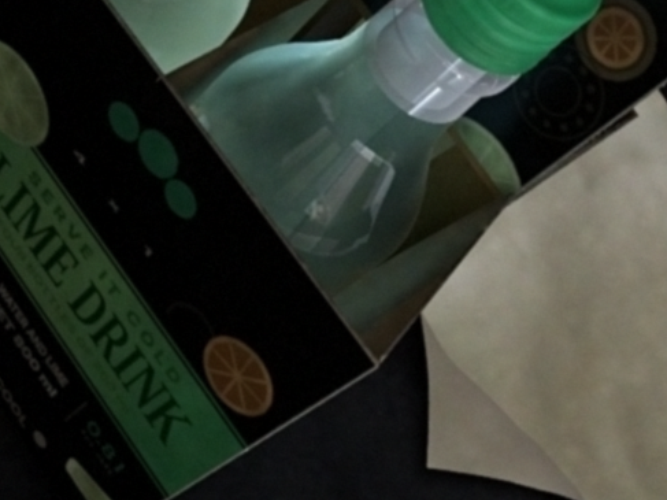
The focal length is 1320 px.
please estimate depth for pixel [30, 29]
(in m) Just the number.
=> 0.240
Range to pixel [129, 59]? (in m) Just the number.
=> 0.227
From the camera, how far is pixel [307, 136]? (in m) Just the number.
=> 0.230
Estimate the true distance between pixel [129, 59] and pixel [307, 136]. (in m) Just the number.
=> 0.033
